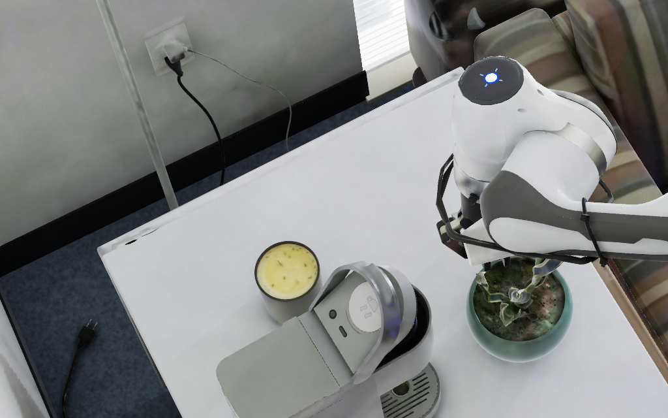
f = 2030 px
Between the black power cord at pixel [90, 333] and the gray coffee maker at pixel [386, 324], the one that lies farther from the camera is the black power cord.
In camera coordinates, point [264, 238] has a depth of 9 feet.
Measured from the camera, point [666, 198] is 7 feet away.
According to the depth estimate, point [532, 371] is 9 feet from the camera.
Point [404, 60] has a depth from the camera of 12 feet.
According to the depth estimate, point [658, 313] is 9 feet from the camera.
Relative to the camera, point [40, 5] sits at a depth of 10 feet.
